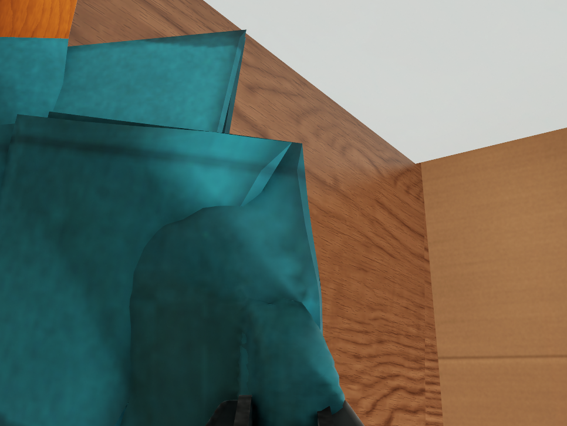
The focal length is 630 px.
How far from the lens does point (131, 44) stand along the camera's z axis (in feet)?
0.758

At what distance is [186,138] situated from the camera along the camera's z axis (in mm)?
120

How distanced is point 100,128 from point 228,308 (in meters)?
0.051

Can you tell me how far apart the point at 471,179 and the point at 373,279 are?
21.1 cm

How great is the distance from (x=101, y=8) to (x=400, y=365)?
500 mm

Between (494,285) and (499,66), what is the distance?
0.285 m

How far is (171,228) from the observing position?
11.8 cm

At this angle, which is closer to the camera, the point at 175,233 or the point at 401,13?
the point at 175,233

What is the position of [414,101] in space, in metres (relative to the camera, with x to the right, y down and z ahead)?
(0.145, -0.123, 0.691)

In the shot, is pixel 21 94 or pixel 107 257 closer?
pixel 107 257

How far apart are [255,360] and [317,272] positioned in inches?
0.90

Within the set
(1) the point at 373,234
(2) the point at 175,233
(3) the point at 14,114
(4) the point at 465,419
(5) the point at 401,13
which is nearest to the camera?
(2) the point at 175,233

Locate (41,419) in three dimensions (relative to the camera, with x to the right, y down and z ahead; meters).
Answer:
(-0.046, 0.039, 0.120)

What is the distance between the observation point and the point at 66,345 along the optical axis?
121 millimetres

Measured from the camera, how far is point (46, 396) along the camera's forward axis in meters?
0.120

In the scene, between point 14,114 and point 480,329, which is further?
point 480,329

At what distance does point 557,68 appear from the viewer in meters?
0.617

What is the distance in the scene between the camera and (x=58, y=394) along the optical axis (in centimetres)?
12.0

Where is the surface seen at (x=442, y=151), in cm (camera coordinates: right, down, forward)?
(20.6, -7.9, 80.6)

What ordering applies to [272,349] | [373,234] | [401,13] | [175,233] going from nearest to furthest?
[272,349] < [175,233] < [401,13] < [373,234]

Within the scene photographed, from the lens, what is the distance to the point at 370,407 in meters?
0.661

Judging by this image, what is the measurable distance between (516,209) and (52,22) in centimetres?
61.3

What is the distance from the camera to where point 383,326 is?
27.92 inches
